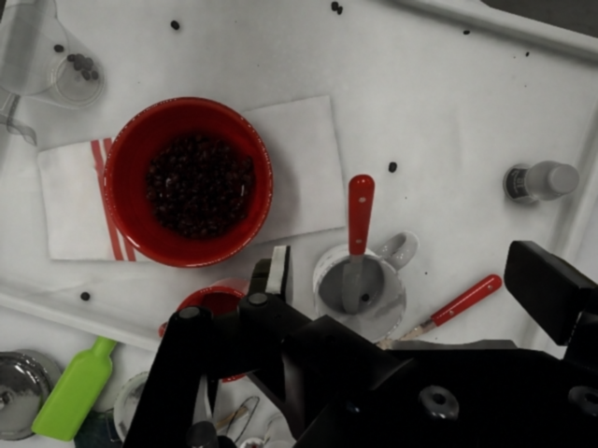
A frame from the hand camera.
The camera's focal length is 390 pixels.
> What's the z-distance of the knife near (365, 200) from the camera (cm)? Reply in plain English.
The knife near (365, 200) has a depth from the camera of 26.2 cm.
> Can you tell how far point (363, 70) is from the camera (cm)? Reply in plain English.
The camera sees point (363, 70) at a depth of 42.0 cm.
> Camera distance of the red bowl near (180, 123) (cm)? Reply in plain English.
The picture puts the red bowl near (180, 123) at a depth of 39.7 cm.
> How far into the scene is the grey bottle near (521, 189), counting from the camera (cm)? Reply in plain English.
From the lens, the grey bottle near (521, 189) is about 39.5 cm away.
